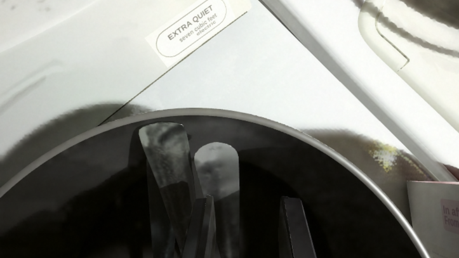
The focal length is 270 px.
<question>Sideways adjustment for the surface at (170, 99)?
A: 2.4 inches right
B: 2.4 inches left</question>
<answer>B: 2.4 inches left</answer>
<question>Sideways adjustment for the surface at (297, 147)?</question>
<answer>0.8 inches right</answer>
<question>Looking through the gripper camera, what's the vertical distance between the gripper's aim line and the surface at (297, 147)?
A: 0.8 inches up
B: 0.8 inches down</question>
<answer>A: 0.8 inches up</answer>
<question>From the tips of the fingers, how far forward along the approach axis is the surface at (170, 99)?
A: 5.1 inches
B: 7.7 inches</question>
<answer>A: 5.1 inches</answer>
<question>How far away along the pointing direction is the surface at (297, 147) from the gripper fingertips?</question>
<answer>0.7 inches</answer>
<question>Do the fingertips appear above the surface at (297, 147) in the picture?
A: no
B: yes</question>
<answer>A: no</answer>
